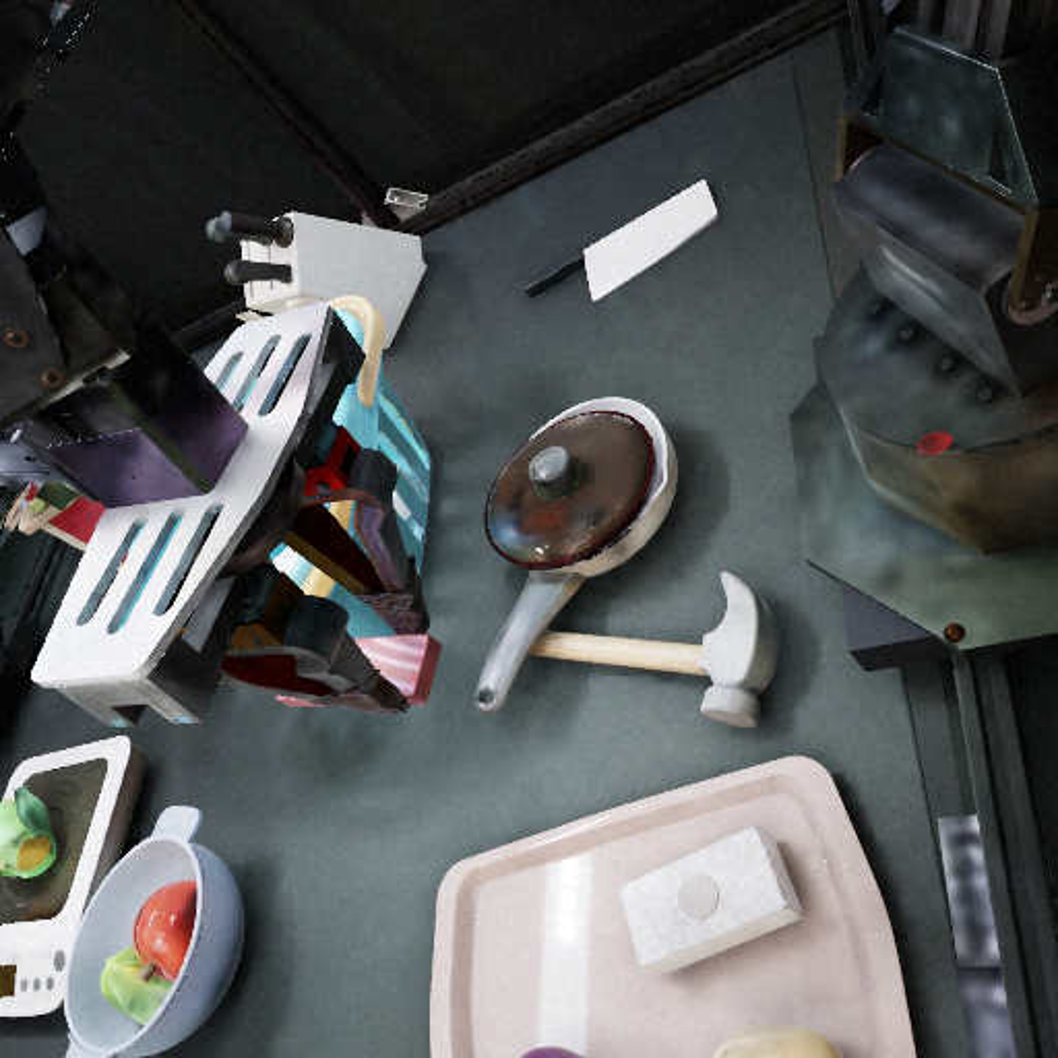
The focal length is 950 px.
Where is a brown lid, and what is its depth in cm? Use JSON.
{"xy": [589, 474], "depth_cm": 54.4}
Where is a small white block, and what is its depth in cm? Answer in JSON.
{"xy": [742, 908], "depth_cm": 39.7}
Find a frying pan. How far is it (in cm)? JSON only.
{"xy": [556, 583], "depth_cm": 54.0}
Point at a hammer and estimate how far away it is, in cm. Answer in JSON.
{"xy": [726, 662], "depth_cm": 45.6}
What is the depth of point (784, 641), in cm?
47.3
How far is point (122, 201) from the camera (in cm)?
91.6
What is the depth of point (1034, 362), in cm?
32.5
